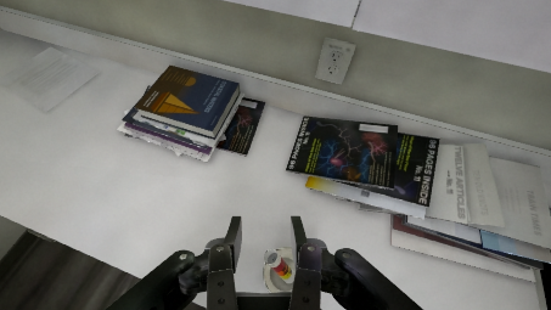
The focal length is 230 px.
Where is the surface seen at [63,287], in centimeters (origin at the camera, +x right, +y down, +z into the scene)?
(-116.2, 72.6, 120.1)

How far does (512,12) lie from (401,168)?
478mm

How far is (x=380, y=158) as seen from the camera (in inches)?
23.09

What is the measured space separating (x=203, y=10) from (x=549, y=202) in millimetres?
1036

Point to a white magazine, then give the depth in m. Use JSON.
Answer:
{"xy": [451, 156], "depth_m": 0.572}

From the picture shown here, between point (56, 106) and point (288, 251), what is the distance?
0.870 metres

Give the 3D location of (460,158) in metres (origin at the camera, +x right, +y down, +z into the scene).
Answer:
(0.451, 0.009, 0.563)

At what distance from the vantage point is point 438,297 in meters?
0.505

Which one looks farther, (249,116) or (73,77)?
(73,77)

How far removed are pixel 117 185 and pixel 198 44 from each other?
46.0 centimetres

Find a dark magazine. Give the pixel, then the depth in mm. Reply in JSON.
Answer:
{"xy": [355, 161], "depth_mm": 601}

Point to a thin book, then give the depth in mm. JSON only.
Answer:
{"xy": [157, 124], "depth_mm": 646}

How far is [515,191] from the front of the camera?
0.549 metres

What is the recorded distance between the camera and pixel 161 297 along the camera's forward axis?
0.337ft

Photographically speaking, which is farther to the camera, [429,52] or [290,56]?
[290,56]

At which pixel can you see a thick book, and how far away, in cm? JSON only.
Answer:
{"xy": [198, 96], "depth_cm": 65.4}

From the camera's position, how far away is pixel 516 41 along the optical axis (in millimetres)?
146

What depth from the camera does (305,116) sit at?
2.414 feet

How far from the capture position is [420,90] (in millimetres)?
554

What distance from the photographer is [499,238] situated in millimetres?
506

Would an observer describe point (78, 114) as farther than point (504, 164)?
Yes
